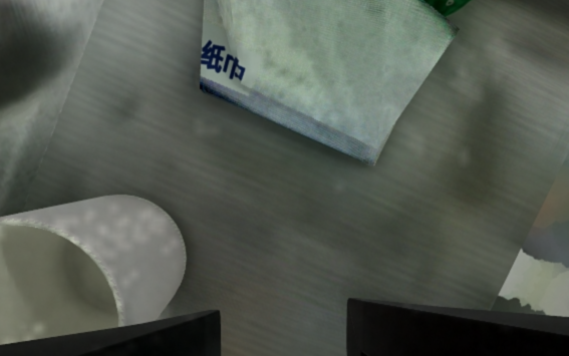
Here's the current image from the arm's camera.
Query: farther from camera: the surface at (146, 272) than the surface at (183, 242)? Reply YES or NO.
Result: NO
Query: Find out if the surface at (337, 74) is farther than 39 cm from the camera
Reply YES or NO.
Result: NO
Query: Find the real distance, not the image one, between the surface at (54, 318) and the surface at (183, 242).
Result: 7.9 cm
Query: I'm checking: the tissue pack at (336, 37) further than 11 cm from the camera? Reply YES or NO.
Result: YES
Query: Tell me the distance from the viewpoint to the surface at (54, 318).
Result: 19.0 cm
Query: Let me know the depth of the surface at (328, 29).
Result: 18.1 cm
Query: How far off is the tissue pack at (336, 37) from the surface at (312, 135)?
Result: 5.7 cm
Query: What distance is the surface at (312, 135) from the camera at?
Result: 20.8 cm
